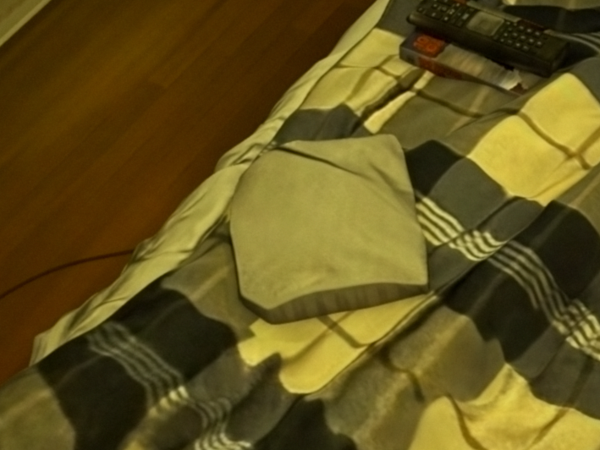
Looking through the camera, the book located at [488, 69] is about 137 centimeters away.
Point [311, 117] lies at a distance from the book located at [488, 69] of about 21 centimeters.
Along the camera's viewing axis, the folded cloth located at [285, 241] is 120 centimeters out.
Point [266, 211] has a depth from the camera of 124 centimeters.
The estimated depth of the black remote control located at [495, 30] from the camera is 136 centimeters.
The estimated distance from the black remote control located at [495, 30] to the folded cloth located at [285, 241] is 37 centimeters.
Between point [420, 271] and point [441, 53], the one closer to the camera is point [420, 271].
Of the pair point [311, 117] and point [224, 331], the one farther out is point [311, 117].
